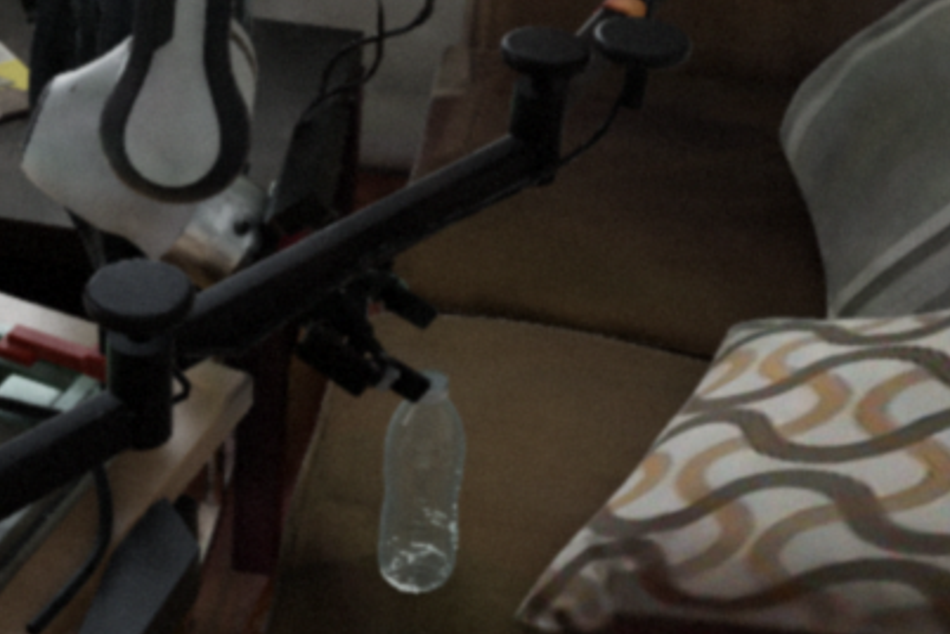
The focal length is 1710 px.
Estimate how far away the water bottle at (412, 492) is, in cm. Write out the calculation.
True size ≈ 5.7 cm
Opposite edges: (385, 490), (458, 497)
Size in the image = sqrt((458 - 385)^2 + (497 - 490)^2) = 73 px
Depth = focal length * true size / size in the image = 1710 * 5.7 / 73 = 133.5 cm
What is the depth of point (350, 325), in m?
1.26
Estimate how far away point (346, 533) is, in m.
1.45
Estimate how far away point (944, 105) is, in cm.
176.1
